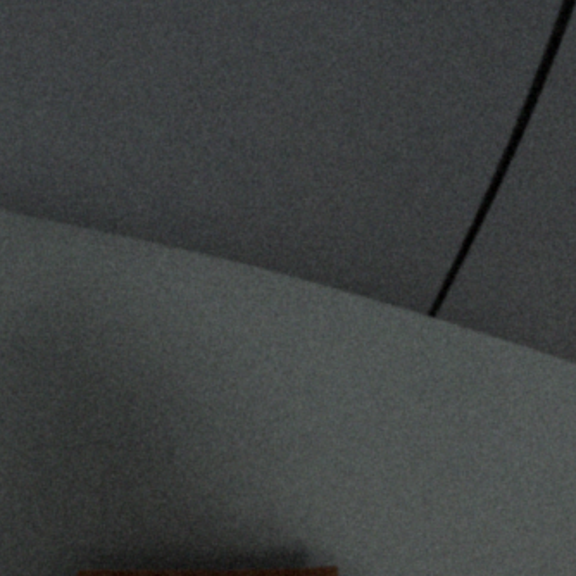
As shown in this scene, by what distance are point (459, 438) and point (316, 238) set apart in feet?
0.32

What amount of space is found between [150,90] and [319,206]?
0.252ft

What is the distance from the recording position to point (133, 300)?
235 millimetres

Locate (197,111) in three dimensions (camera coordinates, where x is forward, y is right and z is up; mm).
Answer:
(195, -31, 64)

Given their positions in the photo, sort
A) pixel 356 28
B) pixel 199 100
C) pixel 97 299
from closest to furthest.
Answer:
pixel 356 28 → pixel 199 100 → pixel 97 299

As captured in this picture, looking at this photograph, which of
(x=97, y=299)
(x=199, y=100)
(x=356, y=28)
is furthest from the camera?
(x=97, y=299)

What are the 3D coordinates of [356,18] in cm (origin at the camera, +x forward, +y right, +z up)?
(15.6, 2.2, 8.1)

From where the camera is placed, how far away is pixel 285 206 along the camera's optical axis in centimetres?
22.2

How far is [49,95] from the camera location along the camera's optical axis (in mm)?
201

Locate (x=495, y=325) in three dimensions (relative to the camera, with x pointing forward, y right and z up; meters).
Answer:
(0.241, 0.093, -0.015)

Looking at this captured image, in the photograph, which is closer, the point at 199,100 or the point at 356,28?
the point at 356,28

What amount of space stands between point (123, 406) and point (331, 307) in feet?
0.32

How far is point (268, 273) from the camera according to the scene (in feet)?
0.83

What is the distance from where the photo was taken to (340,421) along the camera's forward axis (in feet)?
0.69

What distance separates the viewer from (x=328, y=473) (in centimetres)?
19.7

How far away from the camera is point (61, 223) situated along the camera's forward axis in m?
0.26

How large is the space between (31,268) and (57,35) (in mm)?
110

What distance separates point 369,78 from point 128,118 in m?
0.09

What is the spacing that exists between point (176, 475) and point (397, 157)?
0.14 metres

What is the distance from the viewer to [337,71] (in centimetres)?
17.2

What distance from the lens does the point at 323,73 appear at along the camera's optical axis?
17.3 centimetres
